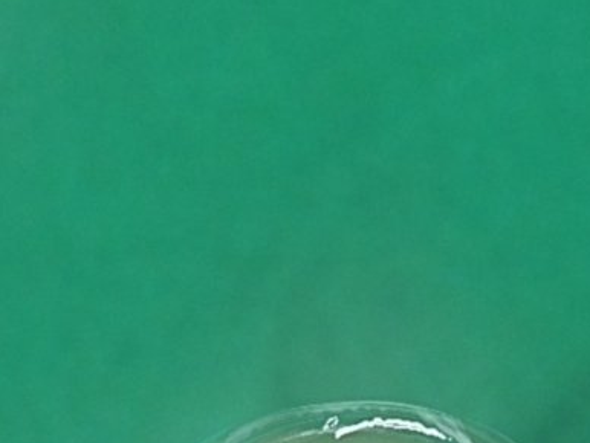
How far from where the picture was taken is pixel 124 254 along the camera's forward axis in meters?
0.169

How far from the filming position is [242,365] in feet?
0.565

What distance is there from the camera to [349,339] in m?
0.169

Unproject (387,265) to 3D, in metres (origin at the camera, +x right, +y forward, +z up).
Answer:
(0.020, 0.164, -0.009)

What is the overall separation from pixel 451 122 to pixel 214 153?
0.050 metres

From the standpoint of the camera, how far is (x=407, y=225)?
0.162m

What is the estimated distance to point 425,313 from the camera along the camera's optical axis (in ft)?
0.545

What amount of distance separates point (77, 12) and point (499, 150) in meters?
0.092

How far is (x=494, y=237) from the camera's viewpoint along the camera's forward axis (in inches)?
6.34

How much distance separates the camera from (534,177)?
158 mm

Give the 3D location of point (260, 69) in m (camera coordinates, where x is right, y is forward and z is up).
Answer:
(-0.007, 0.158, 0.032)

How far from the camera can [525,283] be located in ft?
0.534

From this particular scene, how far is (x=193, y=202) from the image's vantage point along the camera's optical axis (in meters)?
0.165

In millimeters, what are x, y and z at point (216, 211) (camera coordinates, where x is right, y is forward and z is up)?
(-17, 165, 2)
